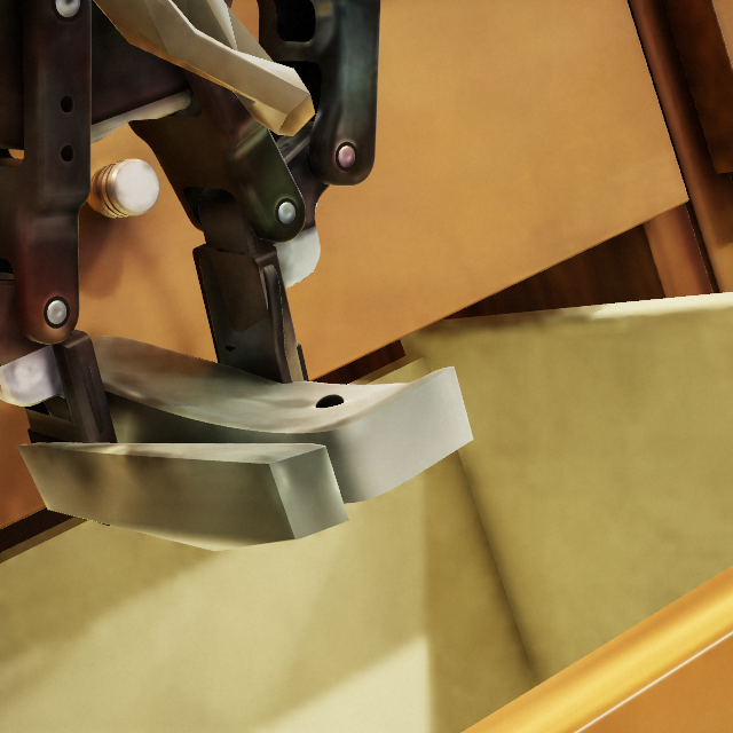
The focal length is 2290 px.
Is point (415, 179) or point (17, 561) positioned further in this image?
point (17, 561)

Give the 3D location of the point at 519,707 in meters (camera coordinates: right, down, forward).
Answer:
(0.020, 0.045, 0.300)

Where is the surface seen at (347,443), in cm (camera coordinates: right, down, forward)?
(-0.3, 1.4, 41.8)

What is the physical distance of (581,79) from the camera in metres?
0.619

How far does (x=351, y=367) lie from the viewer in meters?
0.795

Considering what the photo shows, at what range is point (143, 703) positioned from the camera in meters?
0.647

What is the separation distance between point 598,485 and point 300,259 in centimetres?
22.1

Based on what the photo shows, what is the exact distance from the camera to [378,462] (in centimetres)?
41.9

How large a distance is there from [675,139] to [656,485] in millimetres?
101

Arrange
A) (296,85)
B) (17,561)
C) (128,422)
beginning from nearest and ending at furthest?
(296,85) < (128,422) < (17,561)

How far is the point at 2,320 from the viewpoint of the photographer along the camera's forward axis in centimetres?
42.3

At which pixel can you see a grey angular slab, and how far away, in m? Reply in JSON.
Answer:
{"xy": [194, 486], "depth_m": 0.409}

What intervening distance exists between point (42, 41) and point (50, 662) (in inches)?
10.35

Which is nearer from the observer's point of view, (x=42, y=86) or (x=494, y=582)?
(x=42, y=86)

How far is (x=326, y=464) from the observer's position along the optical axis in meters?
0.414

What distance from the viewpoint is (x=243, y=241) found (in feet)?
1.513

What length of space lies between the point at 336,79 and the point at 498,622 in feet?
0.978

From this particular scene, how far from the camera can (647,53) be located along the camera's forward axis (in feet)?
2.155
